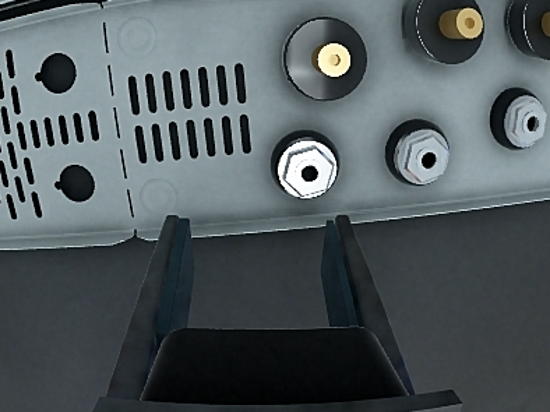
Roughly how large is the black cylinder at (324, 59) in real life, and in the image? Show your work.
Actual span ≈ 3.1 cm
Endpoints: (324, 16), (324, 100)
Span in the image = 100 - 16 = 84 px
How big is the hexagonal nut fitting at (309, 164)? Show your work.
Actual span ≈ 2.9 cm
Endpoints: (269, 164), (340, 164)
Span in the image = 340 - 269 = 71 px
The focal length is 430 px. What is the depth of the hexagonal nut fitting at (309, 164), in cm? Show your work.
Depth = focal length · actual span / span in the image = 430 · 2.9 / 71 = 17.6 cm
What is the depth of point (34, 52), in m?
0.167
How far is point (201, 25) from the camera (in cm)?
16.6
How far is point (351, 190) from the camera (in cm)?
18.7
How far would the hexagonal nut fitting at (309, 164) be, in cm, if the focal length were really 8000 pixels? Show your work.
Depth = focal length · actual span / span in the image = 8000 · 2.9 / 71 = 326.8 cm
